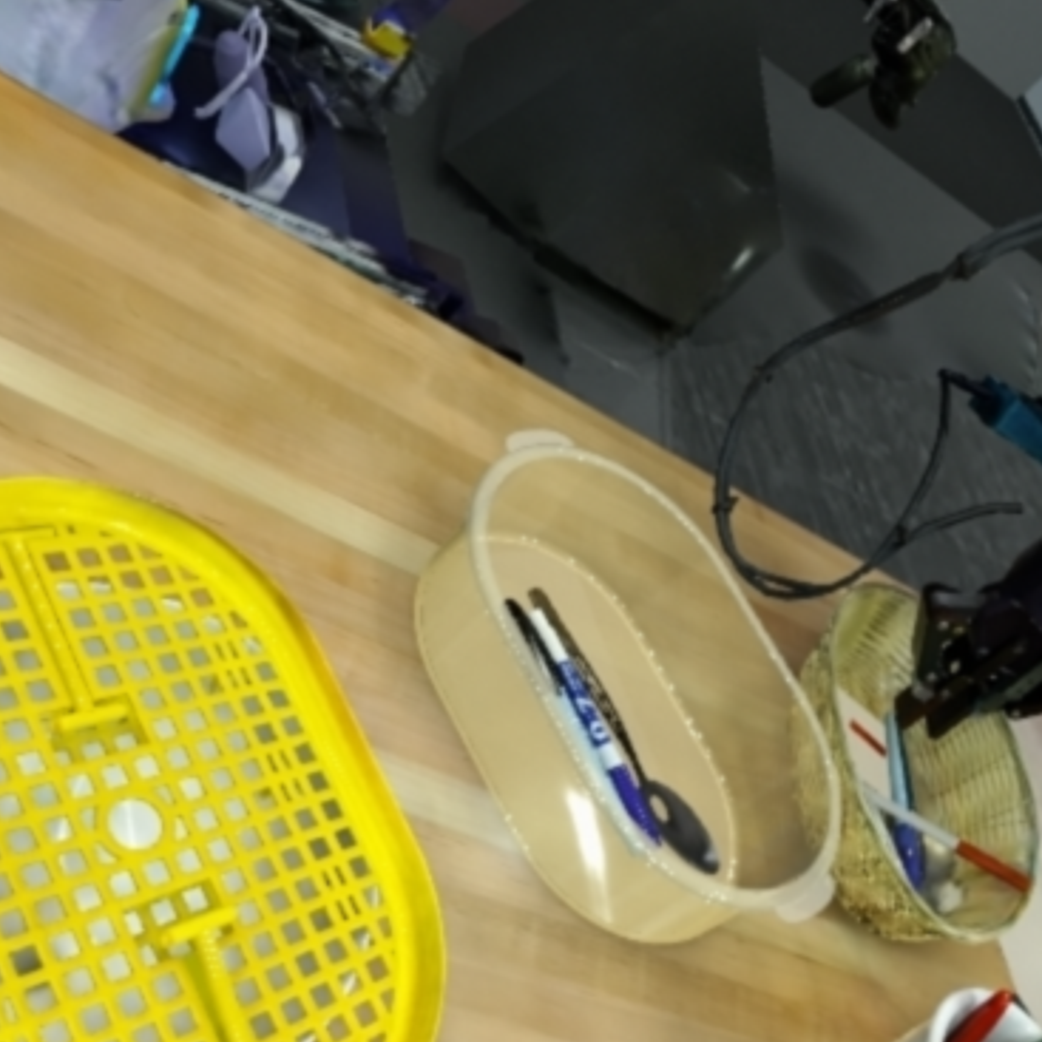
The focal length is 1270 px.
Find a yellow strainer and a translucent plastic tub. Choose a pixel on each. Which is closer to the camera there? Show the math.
Yellow strainer: at (415, 952), depth: about 41.7 cm
Translucent plastic tub: at (682, 705), depth: about 70.3 cm
Compare the depths: 41.7 < 70.3
Answer: yellow strainer
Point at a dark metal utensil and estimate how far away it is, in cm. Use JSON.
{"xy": [702, 850], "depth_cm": 63.8}
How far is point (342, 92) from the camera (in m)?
1.04
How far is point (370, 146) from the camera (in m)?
1.05
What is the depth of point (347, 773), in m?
0.44
